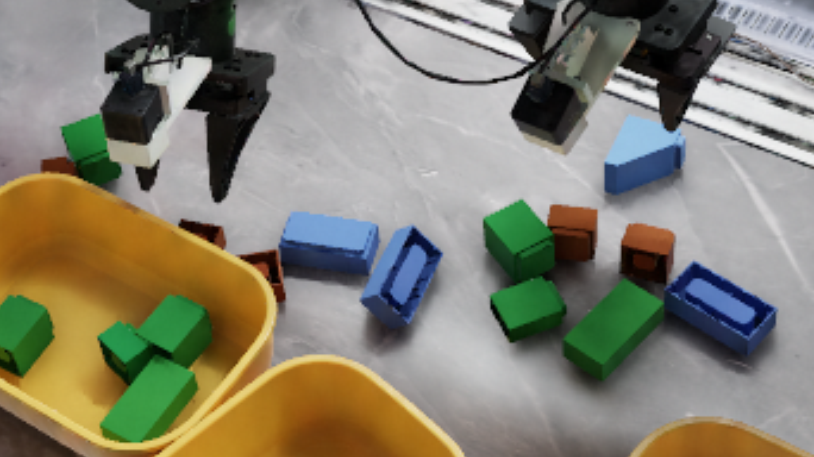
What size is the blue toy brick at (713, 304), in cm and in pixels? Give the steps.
Real size ≈ 6.9 cm
Edges: (673, 281), (767, 335)
Size in pixels = √((767 − 673)² + (335 − 281)²) = 108 px
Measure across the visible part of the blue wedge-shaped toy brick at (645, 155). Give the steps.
Real size ≈ 4.8 cm
Edges: (636, 187), (656, 122)
Size in pixels = √((656 − 636)² + (187 − 122)²) = 68 px
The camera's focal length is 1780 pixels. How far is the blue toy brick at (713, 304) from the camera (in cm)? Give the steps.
Depth = focal length × real size / size in pixels = 1780 × 6.9 / 108 = 113.7 cm
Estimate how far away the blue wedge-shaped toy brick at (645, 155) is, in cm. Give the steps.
Depth = focal length × real size / size in pixels = 1780 × 4.8 / 68 = 125.6 cm
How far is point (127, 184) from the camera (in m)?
1.333
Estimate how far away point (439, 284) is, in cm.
122.5
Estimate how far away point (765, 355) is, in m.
1.146
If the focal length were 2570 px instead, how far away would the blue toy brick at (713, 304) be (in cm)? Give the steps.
Depth = focal length × real size / size in pixels = 2570 × 6.9 / 108 = 164.2 cm
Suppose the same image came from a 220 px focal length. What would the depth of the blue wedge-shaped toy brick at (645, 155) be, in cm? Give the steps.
Depth = focal length × real size / size in pixels = 220 × 4.8 / 68 = 15.5 cm
